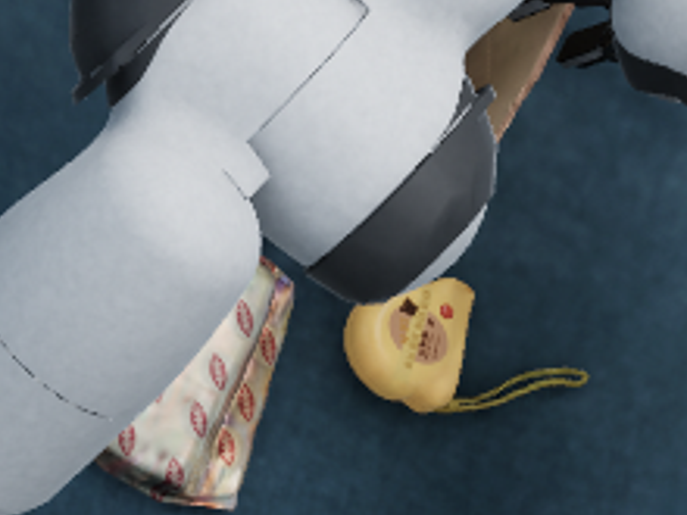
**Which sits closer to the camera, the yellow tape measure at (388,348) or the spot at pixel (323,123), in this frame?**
the spot at pixel (323,123)

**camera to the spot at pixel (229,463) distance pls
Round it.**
3.4 m.

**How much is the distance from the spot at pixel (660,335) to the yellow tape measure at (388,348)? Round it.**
Roughly 0.2 m.

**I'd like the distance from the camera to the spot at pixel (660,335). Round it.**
It's 3.6 m away.

